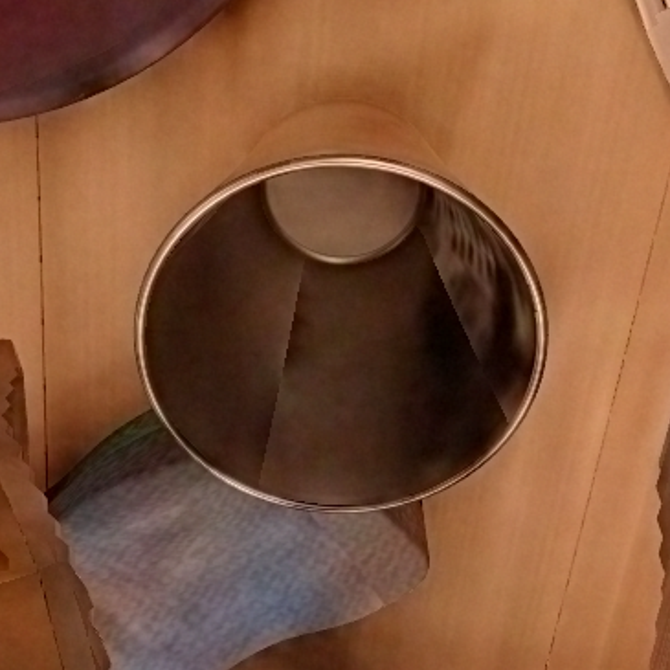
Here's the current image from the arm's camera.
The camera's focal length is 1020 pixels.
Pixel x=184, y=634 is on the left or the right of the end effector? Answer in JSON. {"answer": "left"}
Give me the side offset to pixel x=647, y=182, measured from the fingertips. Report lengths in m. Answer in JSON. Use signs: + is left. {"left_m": -0.073}
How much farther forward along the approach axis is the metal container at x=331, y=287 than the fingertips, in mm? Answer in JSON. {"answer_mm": 71}
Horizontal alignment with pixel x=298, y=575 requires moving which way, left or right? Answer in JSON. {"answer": "left"}
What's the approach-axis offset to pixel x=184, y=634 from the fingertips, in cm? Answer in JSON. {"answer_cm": 5.2}
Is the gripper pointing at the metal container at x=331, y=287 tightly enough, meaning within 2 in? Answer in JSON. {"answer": true}
